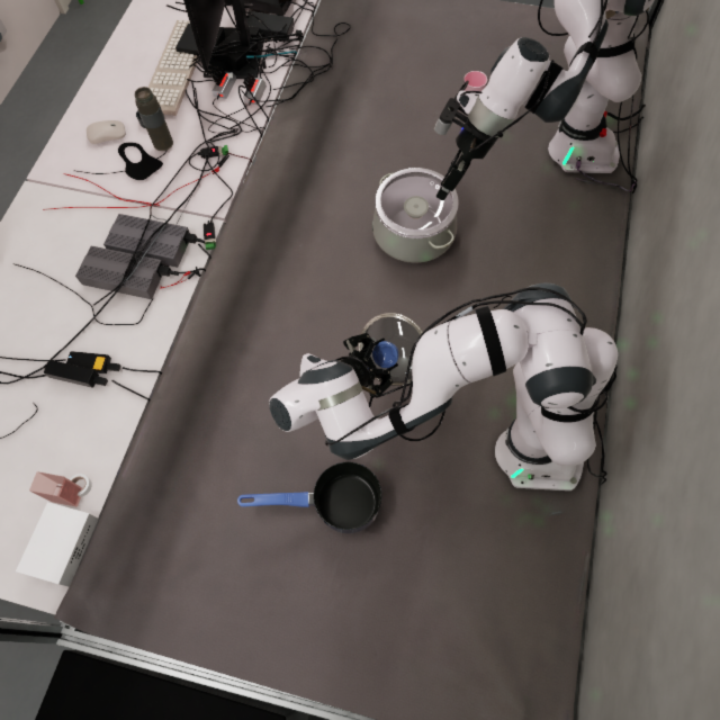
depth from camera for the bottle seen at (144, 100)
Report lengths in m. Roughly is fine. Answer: 2.0 m
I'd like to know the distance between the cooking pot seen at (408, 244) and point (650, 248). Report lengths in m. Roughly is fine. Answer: 0.6 m
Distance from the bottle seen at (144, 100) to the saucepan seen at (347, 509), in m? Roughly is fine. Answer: 1.4 m
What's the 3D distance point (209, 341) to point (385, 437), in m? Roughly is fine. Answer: 0.9 m
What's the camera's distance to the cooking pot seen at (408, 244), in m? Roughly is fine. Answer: 1.9 m
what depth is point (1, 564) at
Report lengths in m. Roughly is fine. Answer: 1.6 m
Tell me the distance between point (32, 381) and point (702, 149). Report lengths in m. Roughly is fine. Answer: 1.8 m
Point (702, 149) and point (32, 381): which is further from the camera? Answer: point (32, 381)
